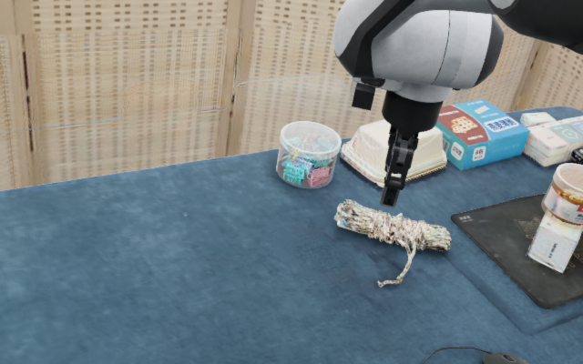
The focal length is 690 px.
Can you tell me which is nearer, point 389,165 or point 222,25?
point 389,165

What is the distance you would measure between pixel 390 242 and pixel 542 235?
0.230 metres

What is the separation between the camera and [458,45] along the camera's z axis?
0.729 meters

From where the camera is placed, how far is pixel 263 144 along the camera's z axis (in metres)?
1.828

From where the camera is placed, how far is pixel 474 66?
0.739 m

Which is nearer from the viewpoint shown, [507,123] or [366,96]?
[366,96]

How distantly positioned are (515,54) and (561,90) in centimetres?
17.1

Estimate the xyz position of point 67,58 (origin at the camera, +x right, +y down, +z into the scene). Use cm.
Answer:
(-48.9, -27.0, 151.0)

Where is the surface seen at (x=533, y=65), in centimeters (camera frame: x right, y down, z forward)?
(72.4, -34.8, 206.8)

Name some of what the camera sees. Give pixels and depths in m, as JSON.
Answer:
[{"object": "white box", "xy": [564, 241], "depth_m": 1.023}, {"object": "coiled rope", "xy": [389, 224], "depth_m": 1.028}, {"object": "blue cookie box", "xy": [464, 128], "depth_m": 1.270}]

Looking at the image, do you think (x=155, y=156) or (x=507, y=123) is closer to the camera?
(x=507, y=123)

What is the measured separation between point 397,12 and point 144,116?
1.133 metres

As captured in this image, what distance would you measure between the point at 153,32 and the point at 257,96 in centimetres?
31.8

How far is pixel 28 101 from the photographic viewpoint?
152.3cm

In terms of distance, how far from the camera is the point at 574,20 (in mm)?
347

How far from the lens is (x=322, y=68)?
170.5 centimetres

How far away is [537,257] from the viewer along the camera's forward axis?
1.056 metres

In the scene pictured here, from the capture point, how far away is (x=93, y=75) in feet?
5.112
